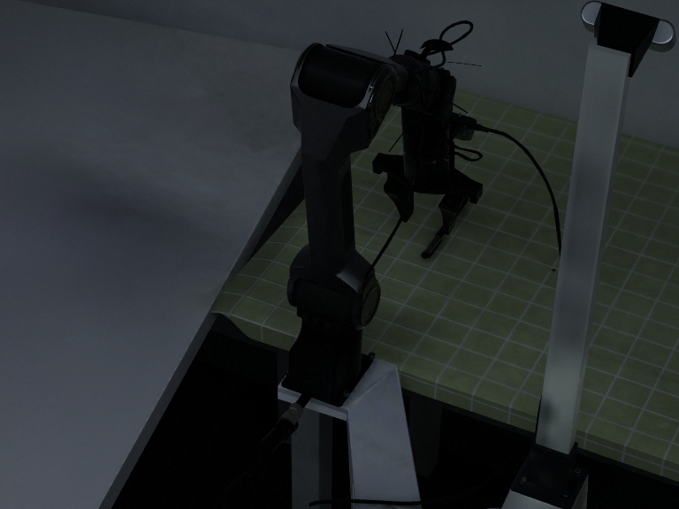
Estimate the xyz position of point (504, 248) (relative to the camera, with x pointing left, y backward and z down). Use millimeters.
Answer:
(-219, -2172, -8)

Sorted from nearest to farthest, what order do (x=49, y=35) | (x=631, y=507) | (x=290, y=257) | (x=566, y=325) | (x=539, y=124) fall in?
(x=566, y=325), (x=290, y=257), (x=539, y=124), (x=49, y=35), (x=631, y=507)

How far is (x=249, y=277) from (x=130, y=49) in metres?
0.58

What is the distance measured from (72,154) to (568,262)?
0.93 meters

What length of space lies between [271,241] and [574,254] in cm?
65.1

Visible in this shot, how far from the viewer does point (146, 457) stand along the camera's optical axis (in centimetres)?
289.1

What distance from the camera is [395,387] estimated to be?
6.459 feet

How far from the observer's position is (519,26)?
2350 millimetres

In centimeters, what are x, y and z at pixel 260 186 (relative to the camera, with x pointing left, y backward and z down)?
(11.0, -227.1, -9.4)

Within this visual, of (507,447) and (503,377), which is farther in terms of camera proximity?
(507,447)

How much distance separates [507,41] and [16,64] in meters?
0.75

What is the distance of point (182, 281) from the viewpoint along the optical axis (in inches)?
83.25

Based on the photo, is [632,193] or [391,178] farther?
[632,193]

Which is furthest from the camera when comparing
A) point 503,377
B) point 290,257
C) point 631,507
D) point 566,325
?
point 631,507

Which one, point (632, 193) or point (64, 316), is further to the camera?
point (632, 193)

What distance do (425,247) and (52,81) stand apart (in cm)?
66.9

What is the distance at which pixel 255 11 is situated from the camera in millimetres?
2545

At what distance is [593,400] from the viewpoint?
1955mm

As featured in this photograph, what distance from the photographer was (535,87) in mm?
2400

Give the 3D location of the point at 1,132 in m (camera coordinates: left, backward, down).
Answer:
(0.488, -2.363, -0.175)

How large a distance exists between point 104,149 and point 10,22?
388mm

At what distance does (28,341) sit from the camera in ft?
6.64

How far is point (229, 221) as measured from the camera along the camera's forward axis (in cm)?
221.1
